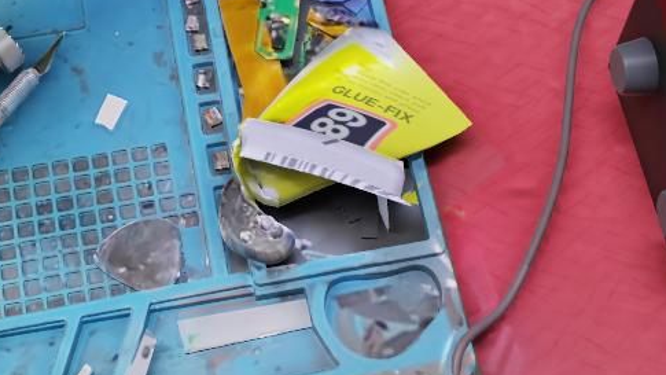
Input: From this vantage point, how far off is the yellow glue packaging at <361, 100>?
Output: 49.6 cm
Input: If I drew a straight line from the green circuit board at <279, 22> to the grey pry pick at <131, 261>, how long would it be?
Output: 11.5 cm
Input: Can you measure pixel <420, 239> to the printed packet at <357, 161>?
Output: 4.0 cm
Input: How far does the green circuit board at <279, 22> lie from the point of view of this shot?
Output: 52.1 cm
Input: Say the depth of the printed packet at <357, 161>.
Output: 48.0 cm
